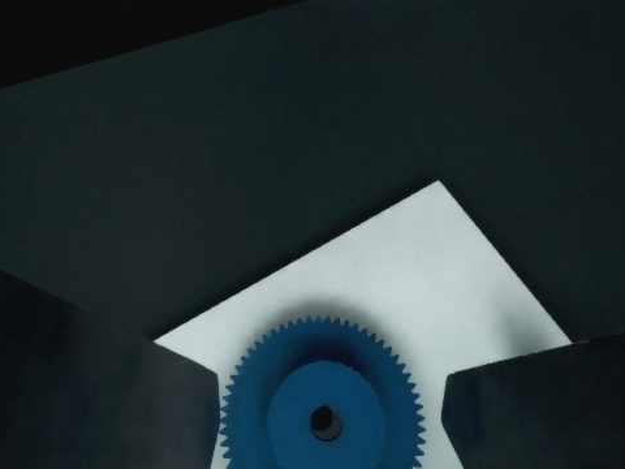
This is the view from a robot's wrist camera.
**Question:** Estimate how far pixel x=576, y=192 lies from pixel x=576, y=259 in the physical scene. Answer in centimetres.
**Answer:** Approximately 3.1cm

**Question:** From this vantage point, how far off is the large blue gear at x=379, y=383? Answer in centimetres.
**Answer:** Approximately 12.4cm

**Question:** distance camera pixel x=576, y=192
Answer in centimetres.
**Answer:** Approximately 17.4cm

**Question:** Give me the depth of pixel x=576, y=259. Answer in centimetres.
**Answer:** Approximately 16.3cm

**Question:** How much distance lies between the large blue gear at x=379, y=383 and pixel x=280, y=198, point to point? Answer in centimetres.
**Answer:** Approximately 8.0cm

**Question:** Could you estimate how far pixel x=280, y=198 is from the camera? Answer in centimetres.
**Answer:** Approximately 16.3cm

